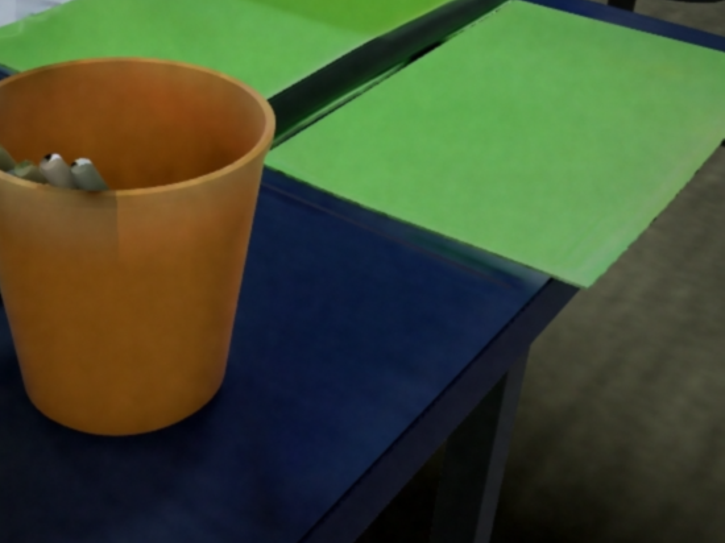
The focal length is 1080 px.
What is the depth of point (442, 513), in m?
1.147
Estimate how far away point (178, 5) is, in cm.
85.0
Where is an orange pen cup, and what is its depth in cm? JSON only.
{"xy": [115, 313], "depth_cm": 39.3}
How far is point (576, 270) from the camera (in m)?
0.558
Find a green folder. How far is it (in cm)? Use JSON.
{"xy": [525, 129], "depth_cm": 69.7}
